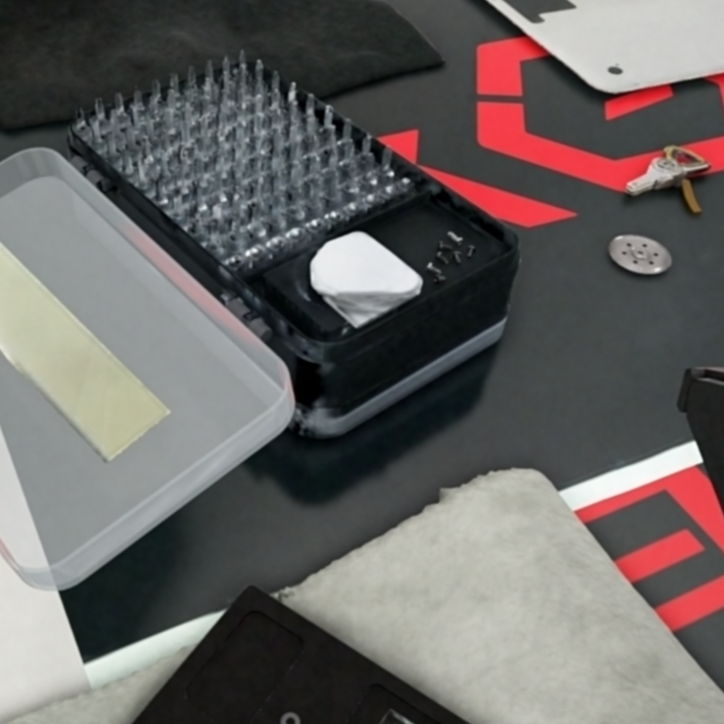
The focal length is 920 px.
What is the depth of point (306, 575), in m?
0.252
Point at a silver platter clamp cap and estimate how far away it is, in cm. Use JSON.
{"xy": [641, 267], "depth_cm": 34.6}
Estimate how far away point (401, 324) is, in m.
0.272
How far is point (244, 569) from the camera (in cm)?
25.2
